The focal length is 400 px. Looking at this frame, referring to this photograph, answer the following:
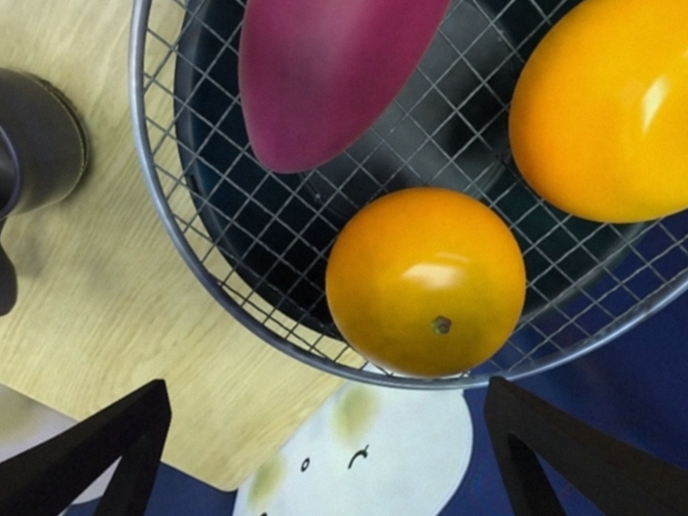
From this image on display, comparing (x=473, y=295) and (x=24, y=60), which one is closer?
(x=473, y=295)

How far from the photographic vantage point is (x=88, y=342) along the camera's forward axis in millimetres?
409

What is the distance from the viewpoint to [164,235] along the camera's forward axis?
1.192ft

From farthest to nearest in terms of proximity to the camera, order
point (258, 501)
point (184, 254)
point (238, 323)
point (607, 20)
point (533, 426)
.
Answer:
point (258, 501)
point (238, 323)
point (184, 254)
point (607, 20)
point (533, 426)

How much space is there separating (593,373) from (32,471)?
280 millimetres

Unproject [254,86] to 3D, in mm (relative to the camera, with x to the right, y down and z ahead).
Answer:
(-27, -52, 119)

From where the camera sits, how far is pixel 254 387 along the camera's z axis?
1.443 feet

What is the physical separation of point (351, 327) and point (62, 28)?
329 mm

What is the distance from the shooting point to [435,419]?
0.348m

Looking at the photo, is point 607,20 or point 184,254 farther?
point 184,254

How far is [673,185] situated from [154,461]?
160mm

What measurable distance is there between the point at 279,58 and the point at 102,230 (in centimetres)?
32.5

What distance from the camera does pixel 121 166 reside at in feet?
1.102

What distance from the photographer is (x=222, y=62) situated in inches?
7.00

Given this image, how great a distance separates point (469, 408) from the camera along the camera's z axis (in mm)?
334

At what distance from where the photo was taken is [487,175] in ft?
0.912

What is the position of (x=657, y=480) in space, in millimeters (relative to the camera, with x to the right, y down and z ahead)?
(48, 34, 63)
